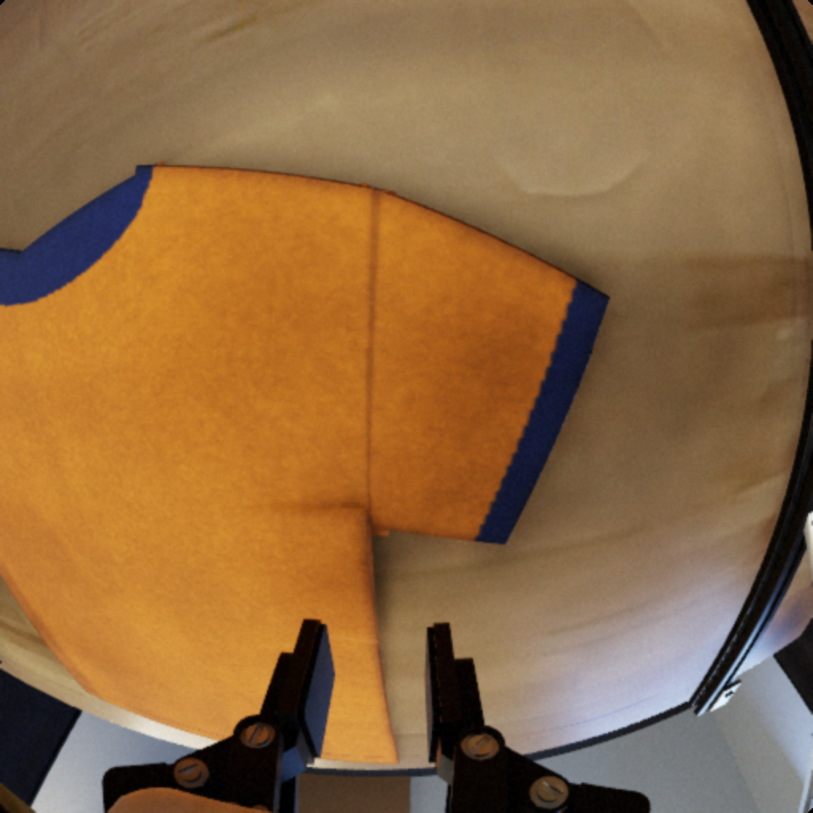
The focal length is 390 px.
| Aim at the spot at 674,372 image vertical direction | up |
| pre-approach fingertip alignment for the spot at 18,229 | 170 millimetres to the left / 163 millimetres up |
| hand-cam up/down offset from the gripper axis to the spot at 672,480 | 44 millimetres up |
| L/R of the spot at 672,480 w.r.t. gripper | right |
| the spot at 674,372 left-right offset from the jaws | 110 millimetres to the right |
